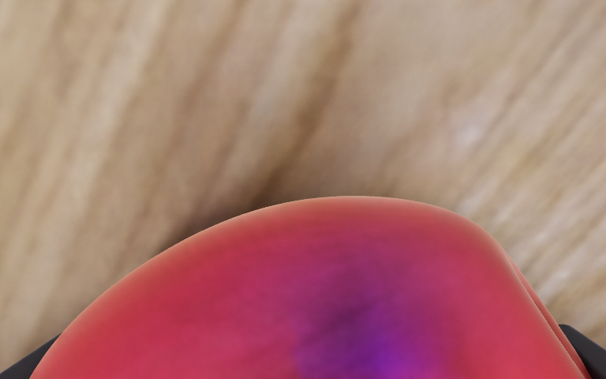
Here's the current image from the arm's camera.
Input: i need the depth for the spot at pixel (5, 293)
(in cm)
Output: 14cm
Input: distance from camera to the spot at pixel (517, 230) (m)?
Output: 0.13m
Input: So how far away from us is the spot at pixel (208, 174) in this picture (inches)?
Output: 5in
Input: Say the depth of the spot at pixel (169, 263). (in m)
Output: 0.08m
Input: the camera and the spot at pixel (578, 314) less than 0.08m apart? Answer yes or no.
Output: no
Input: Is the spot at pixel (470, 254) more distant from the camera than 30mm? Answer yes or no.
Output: yes
